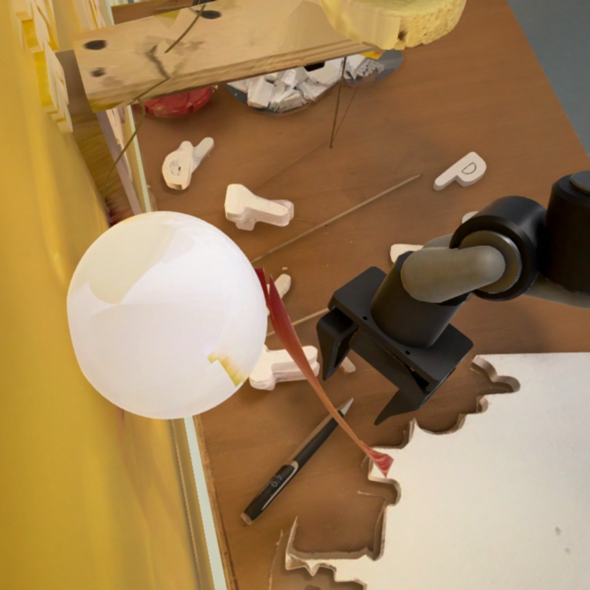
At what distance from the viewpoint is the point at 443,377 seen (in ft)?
1.578

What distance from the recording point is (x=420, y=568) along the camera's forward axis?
0.559 meters

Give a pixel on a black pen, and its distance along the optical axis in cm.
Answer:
[251,510], 58.1 cm

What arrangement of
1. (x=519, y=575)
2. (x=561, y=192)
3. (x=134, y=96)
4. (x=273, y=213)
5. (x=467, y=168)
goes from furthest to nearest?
(x=467, y=168)
(x=273, y=213)
(x=519, y=575)
(x=134, y=96)
(x=561, y=192)

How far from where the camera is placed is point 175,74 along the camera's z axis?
0.418 metres

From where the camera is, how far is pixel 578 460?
0.597m

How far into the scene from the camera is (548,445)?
60.2 centimetres

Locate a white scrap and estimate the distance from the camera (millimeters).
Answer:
(286,101), 761 millimeters

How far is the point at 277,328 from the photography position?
1.228 ft

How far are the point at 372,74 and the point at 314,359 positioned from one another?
0.366 metres

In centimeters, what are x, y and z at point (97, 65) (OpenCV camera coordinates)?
(-12.2, -14.2, 41.8)

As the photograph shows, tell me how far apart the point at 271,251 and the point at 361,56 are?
0.887 feet

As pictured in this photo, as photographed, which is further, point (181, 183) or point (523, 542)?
point (181, 183)

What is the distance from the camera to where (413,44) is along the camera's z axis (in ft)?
1.400

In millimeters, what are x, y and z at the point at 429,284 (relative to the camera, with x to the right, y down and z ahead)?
(89, -7, 446)

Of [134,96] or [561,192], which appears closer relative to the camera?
[561,192]

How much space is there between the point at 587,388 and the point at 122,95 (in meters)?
0.479

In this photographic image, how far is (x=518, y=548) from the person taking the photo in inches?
22.29

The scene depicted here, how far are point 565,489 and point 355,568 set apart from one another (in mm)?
196
